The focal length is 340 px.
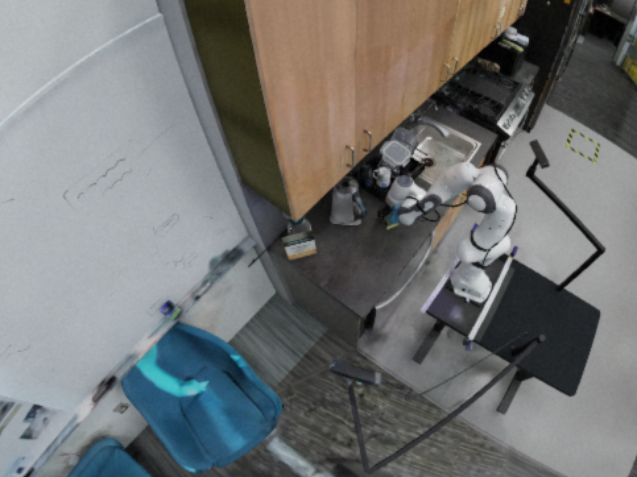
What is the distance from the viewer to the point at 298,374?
2.185 meters

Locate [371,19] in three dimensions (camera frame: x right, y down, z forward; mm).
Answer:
(145, -644, 827)

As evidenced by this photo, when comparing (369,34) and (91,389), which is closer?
(369,34)

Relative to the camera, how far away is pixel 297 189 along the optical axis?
106.5cm

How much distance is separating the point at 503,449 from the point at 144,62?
2800 mm

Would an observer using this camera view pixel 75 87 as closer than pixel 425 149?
Yes

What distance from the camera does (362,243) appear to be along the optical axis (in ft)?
5.553

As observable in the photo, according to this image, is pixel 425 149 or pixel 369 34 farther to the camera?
pixel 425 149

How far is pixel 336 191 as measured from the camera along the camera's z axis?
1.579m

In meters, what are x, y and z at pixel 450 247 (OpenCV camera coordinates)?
(1.073, 0.081, 2.589)

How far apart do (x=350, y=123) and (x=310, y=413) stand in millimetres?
1837

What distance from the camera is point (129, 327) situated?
1405mm

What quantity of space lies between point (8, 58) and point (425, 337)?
259.0cm

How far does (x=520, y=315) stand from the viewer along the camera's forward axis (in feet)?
4.808

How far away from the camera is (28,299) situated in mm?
881

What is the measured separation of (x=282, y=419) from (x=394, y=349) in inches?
35.82

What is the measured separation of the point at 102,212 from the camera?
1.005m
